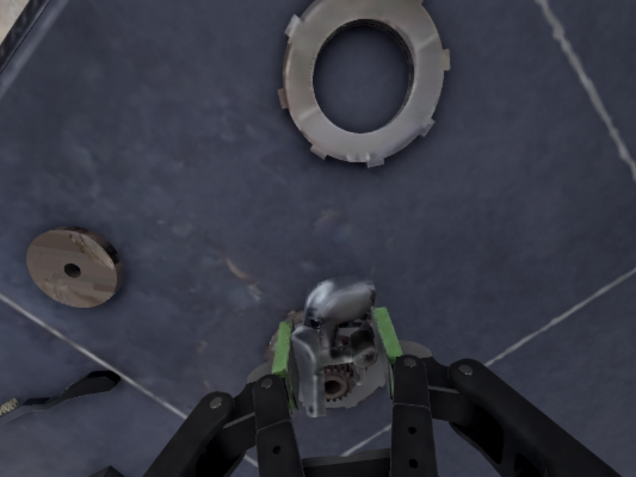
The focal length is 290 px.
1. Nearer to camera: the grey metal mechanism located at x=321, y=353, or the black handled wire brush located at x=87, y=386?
the grey metal mechanism
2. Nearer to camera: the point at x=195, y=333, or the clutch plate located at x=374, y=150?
the clutch plate located at x=374, y=150
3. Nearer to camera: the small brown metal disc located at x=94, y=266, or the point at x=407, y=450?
the point at x=407, y=450
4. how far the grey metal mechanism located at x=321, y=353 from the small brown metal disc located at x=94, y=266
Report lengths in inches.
7.4 inches
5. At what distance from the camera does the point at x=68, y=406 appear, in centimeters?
27.5 centimeters
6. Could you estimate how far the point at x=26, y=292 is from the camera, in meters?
0.235 meters
